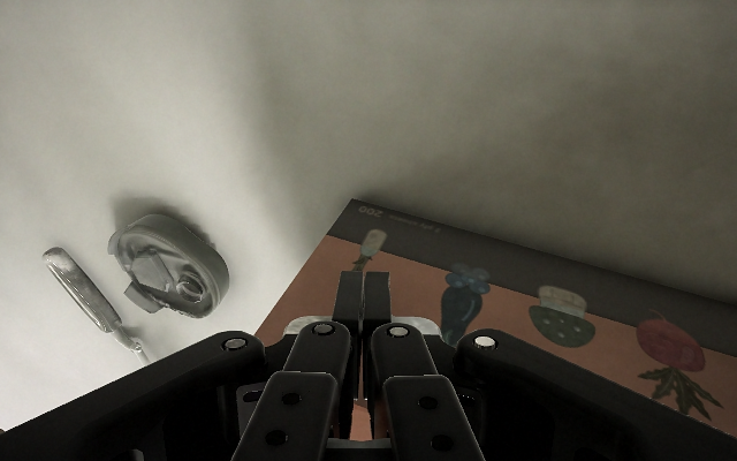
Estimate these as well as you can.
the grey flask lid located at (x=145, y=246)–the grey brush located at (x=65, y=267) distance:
0.115 m.
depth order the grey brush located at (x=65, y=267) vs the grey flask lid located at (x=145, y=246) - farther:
The grey brush.
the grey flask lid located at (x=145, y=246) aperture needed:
0.088 m.
